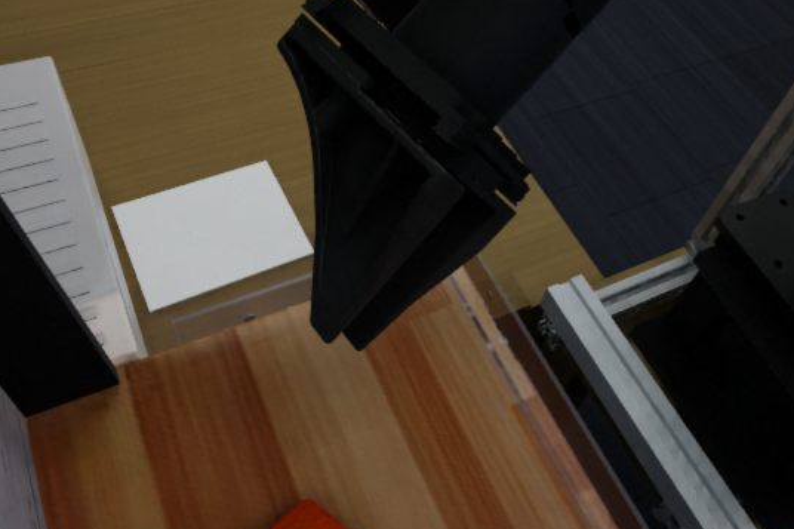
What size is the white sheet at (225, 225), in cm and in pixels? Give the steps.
Real size ~ 14.0 cm
Endpoints: (130, 260), (288, 203)
Apparent size = sqrt((288 - 130)**2 + (260 - 203)**2) = 168 px
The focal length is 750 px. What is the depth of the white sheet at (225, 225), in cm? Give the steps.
Depth = focal length * real size / apparent size = 750 * 14.0 / 168 = 62.5 cm
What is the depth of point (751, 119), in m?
1.516
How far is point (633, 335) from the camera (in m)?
0.570
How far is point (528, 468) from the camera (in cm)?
41.2
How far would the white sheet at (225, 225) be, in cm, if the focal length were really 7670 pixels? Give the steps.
Depth = focal length * real size / apparent size = 7670 * 14.0 / 168 = 639.2 cm
